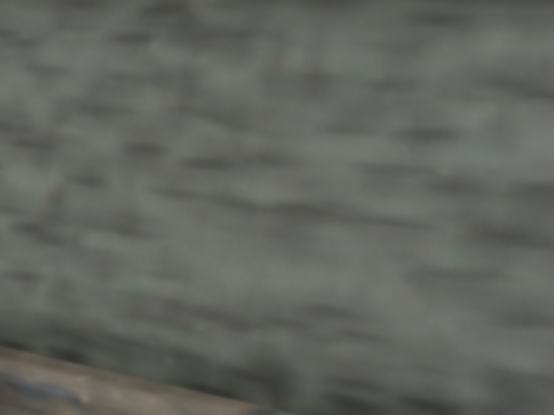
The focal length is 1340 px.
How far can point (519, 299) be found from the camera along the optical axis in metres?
0.280

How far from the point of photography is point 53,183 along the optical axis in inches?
13.98

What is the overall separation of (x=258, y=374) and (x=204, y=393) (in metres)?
0.017

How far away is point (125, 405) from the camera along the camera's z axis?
0.325 m

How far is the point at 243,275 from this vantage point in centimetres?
31.9

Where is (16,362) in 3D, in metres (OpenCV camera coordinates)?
(-0.069, 0.041, 0.348)

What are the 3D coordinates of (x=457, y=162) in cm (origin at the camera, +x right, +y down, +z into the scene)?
(3.8, -0.9, 29.0)

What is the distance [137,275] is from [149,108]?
4.2cm

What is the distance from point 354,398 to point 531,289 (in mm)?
48

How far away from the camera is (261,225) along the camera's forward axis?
0.317m

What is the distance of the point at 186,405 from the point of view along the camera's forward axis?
0.315 m

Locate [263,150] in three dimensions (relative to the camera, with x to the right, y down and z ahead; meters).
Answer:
(-0.003, -0.013, 0.318)

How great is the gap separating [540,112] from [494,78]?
1.3cm

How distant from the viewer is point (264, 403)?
1.027 feet

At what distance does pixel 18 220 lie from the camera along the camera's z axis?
0.362 metres

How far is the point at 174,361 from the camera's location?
329 millimetres
